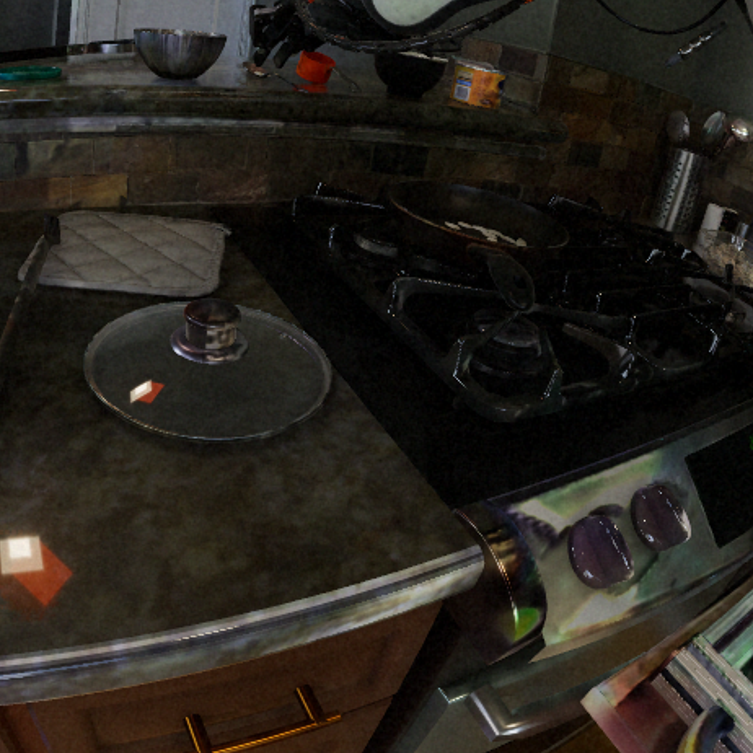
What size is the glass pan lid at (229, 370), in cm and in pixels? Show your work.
Real size ≈ 18.9 cm
Edge pixels: (83, 370), (332, 370)
Size in pixels = 332 - 83 = 249 px
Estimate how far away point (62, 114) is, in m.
0.651
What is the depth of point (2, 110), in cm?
61.4
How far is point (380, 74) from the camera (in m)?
0.863
